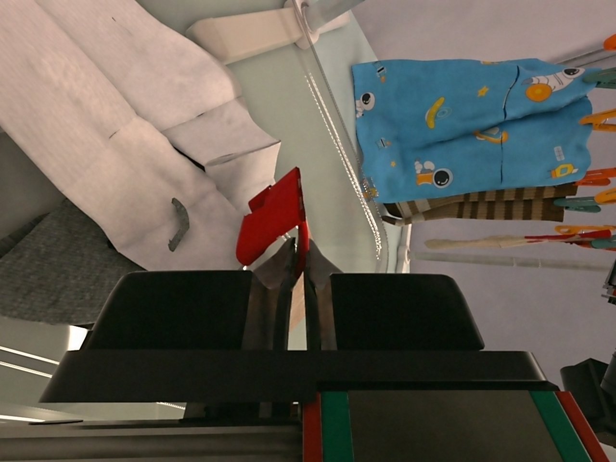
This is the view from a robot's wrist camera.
the blue printed cloth at (416, 157) depth: 43.6 centimeters
depth at the brown striped cloth at (539, 212): 39.0 centimeters
farther of point (116, 121) and point (540, 143): point (540, 143)
foreground pick, point (263, 250) vs point (334, 39): point (263, 250)
point (312, 24) vs point (262, 364) nearer: point (262, 364)
